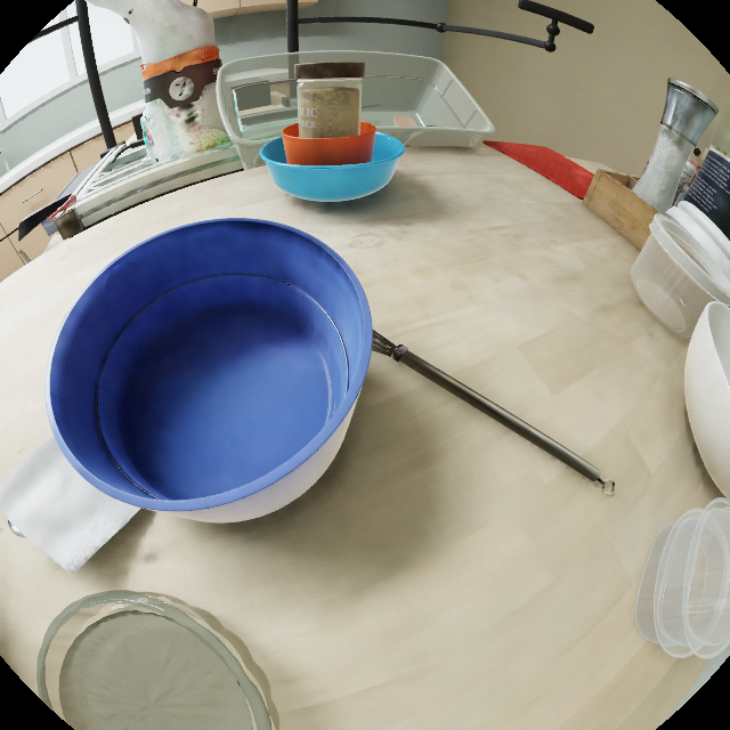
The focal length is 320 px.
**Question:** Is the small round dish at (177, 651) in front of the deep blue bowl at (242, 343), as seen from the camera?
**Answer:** yes

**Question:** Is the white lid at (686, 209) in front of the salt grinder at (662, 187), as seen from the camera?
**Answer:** yes

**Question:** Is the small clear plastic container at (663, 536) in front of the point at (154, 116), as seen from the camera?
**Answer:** yes

